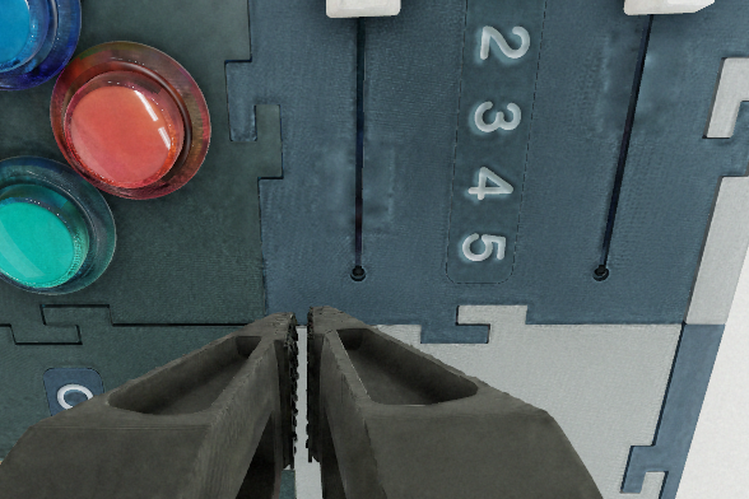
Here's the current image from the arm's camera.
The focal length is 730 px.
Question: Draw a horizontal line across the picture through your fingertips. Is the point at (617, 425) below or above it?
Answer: below

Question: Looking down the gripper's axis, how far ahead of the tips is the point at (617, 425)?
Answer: 3.2 cm

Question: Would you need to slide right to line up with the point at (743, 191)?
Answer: yes

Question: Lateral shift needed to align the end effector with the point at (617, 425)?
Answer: right: 8.0 cm

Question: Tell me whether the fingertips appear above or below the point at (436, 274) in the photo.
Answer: below

